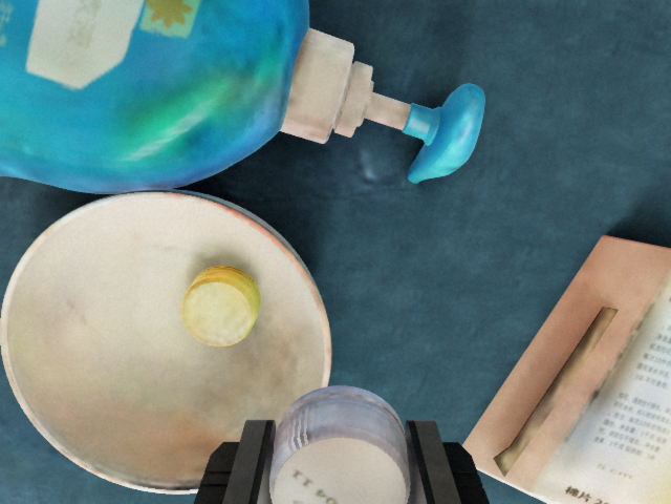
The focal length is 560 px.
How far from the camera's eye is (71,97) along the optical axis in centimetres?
15.8

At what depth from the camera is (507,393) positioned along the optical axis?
0.26m

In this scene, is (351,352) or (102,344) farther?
(351,352)

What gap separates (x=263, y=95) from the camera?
0.17m

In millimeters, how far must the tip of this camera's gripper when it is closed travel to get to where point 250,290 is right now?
114

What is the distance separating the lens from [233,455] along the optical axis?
5.01 inches

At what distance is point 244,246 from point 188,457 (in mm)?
89

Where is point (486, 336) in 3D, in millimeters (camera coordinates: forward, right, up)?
(260, 70, -39)

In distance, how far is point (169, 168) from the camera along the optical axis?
17.2 cm

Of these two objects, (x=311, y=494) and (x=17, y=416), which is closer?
(x=311, y=494)

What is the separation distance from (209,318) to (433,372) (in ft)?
0.35

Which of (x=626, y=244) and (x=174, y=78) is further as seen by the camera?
(x=626, y=244)

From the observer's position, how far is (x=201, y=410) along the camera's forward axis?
0.25 metres

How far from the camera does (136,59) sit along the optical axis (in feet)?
0.52

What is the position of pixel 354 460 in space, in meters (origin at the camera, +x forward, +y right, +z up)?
(0.122, 0.004, -0.045)

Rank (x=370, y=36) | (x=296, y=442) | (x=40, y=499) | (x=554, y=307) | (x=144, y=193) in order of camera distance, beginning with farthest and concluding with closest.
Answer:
(x=40, y=499) → (x=554, y=307) → (x=370, y=36) → (x=144, y=193) → (x=296, y=442)

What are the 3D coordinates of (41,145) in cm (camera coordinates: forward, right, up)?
(16.3, -8.6, 3.1)

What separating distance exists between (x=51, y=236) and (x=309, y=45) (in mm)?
107

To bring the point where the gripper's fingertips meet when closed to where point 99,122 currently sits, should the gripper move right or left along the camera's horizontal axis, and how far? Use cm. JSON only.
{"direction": "left", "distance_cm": 6.9}

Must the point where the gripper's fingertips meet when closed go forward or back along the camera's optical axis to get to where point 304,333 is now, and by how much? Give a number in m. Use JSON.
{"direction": "forward", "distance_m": 0.099}

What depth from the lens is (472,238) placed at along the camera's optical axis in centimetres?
24.8

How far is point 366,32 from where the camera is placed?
224 mm

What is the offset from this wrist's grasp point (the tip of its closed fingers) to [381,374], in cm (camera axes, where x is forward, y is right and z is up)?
(13.1, 2.0, -0.6)

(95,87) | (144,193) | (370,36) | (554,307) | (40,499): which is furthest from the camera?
(40,499)

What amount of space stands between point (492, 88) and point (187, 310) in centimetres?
15.6

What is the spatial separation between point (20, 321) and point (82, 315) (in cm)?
3.2

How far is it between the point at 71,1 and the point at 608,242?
22.3 cm
